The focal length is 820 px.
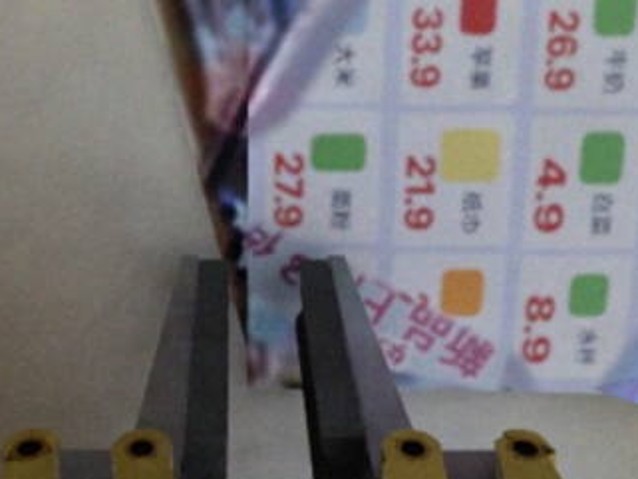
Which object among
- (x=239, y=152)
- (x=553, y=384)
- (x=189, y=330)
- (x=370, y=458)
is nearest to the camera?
(x=370, y=458)

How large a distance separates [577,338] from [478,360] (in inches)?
1.09

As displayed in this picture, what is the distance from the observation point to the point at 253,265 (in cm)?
22.0

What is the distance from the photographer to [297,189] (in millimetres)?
217

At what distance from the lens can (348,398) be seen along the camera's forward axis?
0.512ft

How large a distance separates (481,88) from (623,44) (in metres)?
0.04

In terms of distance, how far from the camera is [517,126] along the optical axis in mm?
220

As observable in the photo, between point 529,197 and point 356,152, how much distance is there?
0.156ft

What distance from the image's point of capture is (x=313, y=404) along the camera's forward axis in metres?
0.18

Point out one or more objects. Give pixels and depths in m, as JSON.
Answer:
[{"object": "square flyer", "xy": [607, 167], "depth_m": 0.224}]

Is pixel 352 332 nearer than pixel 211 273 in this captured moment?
Yes

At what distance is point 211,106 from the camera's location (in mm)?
214

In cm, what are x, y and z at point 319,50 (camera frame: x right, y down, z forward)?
(0.0, -4.8, 21.1)

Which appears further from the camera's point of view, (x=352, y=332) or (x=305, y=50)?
(x=305, y=50)

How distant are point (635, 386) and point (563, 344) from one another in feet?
0.08

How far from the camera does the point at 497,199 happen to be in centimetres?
22.3

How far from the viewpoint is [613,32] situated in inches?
8.55

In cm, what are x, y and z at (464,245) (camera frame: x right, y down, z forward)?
(3.8, 0.2, 22.5)
